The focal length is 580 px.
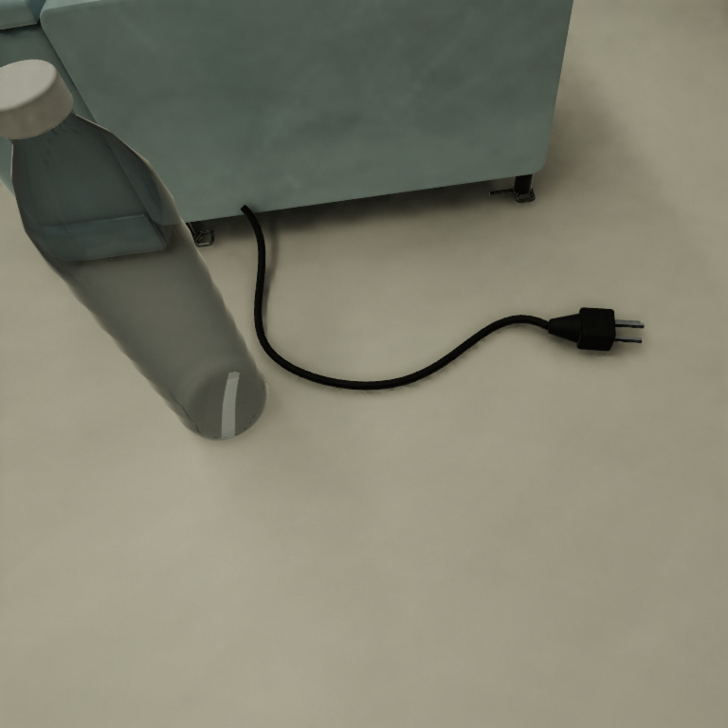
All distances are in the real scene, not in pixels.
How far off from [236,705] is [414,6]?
16.08 inches

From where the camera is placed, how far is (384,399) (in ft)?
1.31

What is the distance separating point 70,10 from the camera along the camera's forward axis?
1.092 ft

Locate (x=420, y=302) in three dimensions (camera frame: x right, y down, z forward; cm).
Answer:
(4.3, -4.7, 43.9)

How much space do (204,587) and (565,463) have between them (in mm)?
232

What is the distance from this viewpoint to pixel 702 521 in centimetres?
33.1

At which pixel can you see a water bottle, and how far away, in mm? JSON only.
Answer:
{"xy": [130, 255], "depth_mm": 246}

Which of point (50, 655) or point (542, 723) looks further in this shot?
point (50, 655)

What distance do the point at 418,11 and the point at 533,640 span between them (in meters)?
0.36

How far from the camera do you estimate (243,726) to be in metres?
0.30

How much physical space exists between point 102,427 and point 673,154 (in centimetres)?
51.0

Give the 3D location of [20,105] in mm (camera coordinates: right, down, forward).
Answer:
(-119, -89, 200)

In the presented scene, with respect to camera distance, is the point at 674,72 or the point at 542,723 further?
the point at 674,72

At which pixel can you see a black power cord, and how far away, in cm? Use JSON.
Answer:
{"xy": [586, 328], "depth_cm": 38.4}

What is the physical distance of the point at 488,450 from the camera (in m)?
0.37

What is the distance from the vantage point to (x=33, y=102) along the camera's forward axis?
7.94 inches

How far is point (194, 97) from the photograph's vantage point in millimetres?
381

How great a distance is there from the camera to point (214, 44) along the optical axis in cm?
35.4

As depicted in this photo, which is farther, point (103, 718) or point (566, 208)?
point (566, 208)
